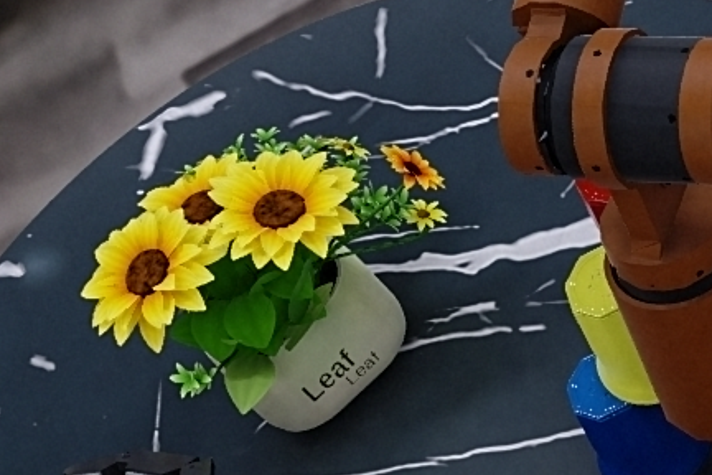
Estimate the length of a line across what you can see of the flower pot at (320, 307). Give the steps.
True size ≈ 17.9 cm
Opposite edges: (134, 219), (402, 308)
Apparent size = √((402 - 134)² + (308 - 219)²) = 282 px
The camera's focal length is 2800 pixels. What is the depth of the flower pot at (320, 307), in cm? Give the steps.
Distance = focal length × true size / apparent size = 2800 × 17.9 / 282 = 177.7 cm
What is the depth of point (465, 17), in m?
1.899
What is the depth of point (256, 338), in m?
1.700
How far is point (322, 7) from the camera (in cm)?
299.7
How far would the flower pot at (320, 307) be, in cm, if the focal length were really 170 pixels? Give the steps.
Distance = focal length × true size / apparent size = 170 × 17.9 / 282 = 10.8 cm
